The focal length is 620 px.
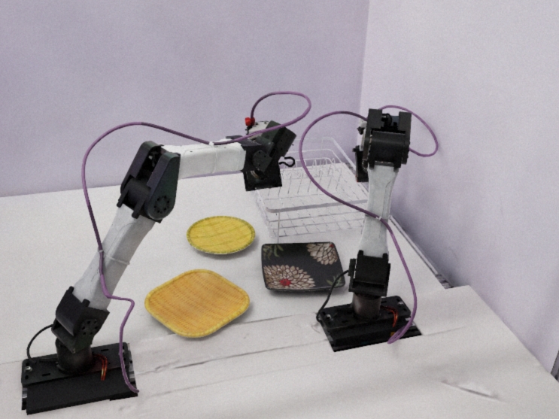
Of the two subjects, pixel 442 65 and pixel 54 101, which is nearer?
pixel 442 65

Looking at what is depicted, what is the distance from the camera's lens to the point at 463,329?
1.368m

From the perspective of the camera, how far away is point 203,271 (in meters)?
1.493

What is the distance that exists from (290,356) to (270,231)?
49.1cm

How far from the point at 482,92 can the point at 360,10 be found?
0.617 meters

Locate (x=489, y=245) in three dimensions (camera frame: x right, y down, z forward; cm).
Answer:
(47.9, 8.2, 141.9)

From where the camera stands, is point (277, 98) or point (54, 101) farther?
point (277, 98)

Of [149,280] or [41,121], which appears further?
[41,121]

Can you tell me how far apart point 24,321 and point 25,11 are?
79.1 cm

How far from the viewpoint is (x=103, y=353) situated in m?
1.242

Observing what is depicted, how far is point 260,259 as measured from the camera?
5.201 feet

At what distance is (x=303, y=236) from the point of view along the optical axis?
1.686 meters

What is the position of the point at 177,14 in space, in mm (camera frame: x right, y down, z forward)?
(-277, -532, 1704)

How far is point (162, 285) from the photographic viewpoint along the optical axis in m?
1.439

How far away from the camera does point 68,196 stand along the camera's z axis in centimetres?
182.7

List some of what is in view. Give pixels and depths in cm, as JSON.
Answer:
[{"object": "black square plate", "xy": [293, 273], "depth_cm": 152.7}, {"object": "white wire dish rack", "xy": [308, 207], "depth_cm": 159.6}, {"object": "round plate", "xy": [211, 231], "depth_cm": 167.4}]

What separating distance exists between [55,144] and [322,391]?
3.564ft

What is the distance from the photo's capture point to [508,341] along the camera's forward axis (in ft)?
4.394
